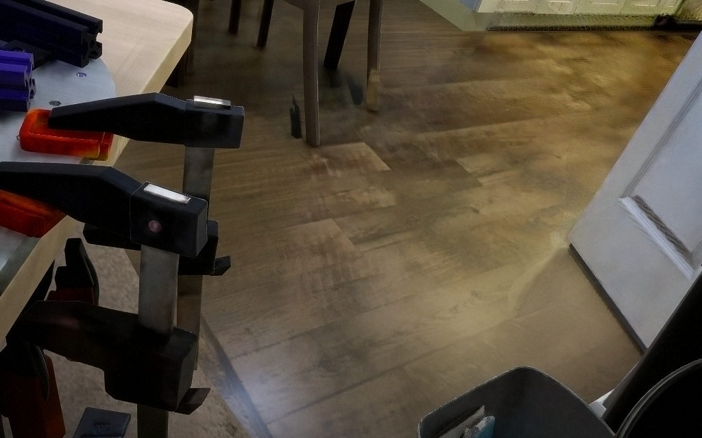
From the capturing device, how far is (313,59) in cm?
168.8

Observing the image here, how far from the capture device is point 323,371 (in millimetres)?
1191

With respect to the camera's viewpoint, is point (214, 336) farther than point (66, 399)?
Yes

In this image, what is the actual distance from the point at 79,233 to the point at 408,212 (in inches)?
33.39

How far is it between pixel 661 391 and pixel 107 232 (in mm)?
480

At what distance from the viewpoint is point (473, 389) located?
0.859m

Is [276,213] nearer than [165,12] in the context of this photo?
No

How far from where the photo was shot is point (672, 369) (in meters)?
0.803

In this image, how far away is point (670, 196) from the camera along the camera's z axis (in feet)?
4.600

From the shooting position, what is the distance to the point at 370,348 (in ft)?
4.161

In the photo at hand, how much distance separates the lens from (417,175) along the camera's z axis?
6.071ft

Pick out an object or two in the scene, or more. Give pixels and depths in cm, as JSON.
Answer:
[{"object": "dining chair", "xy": [310, 24], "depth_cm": 164.1}]

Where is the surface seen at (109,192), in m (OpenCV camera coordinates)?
(-0.103, -0.011, 0.254)

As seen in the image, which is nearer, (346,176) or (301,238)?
(301,238)

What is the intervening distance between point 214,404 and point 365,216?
703mm

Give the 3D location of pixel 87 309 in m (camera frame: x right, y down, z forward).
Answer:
(-0.134, 0.046, 0.303)

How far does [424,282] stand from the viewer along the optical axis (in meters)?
1.473

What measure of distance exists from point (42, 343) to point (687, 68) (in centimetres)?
147.8
